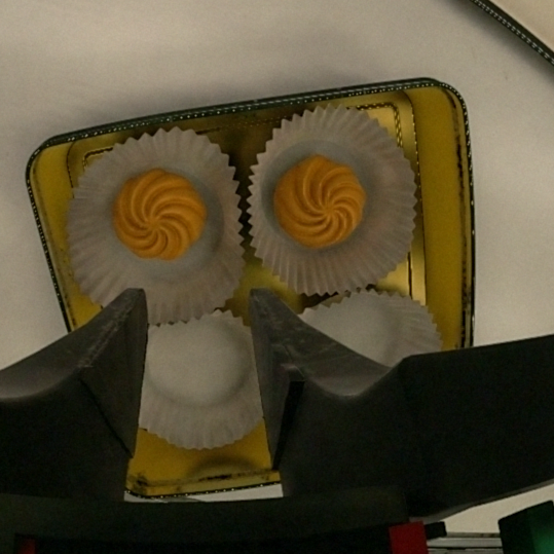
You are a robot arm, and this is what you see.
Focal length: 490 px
What's the minimum gripper opening that fits around the orange cookie at x=322, y=220? Answer: 0.041 metres
